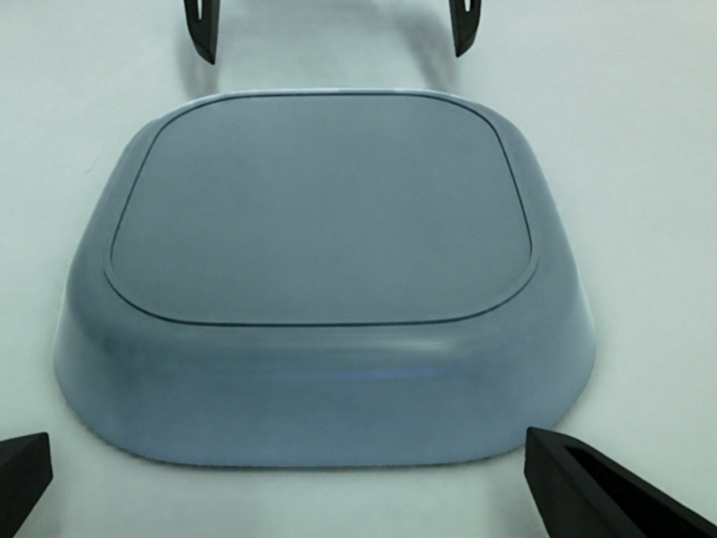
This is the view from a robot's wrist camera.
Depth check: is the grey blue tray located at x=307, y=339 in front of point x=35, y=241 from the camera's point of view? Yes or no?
yes
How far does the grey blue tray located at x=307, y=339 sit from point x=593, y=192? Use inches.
around 4.7 in
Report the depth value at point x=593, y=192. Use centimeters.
around 21.3 cm
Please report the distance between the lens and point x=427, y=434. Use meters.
around 0.137 m
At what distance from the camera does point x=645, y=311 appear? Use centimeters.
around 17.4 cm
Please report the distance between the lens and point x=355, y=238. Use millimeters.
around 157 mm
